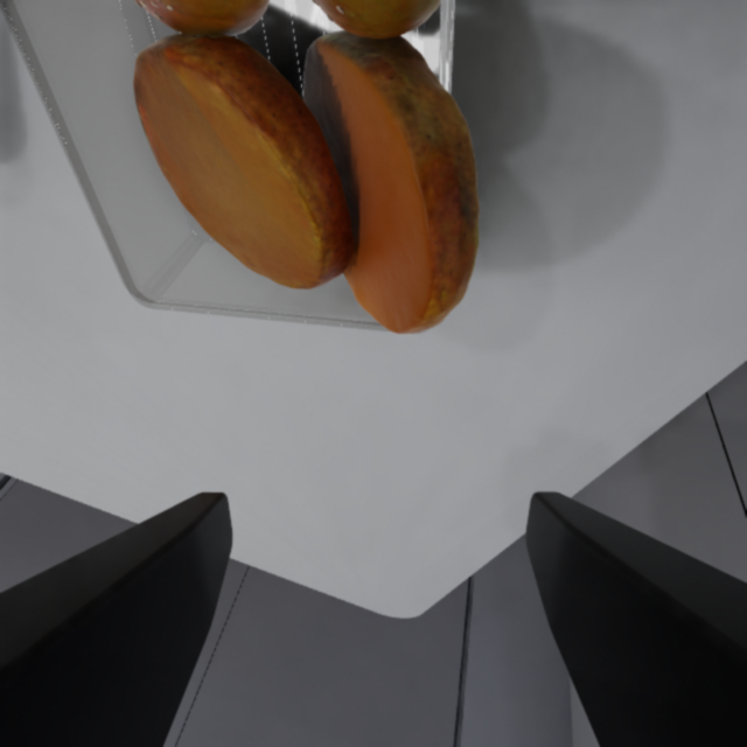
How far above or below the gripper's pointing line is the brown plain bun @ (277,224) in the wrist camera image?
Up: 2.6 centimetres

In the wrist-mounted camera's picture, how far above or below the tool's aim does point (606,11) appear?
Up: 9.1 centimetres

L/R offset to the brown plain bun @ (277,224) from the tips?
Left: 3.5 centimetres

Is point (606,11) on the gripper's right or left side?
Right

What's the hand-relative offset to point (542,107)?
Right: 6.0 centimetres; up: 6.4 centimetres; forward: 14.4 centimetres

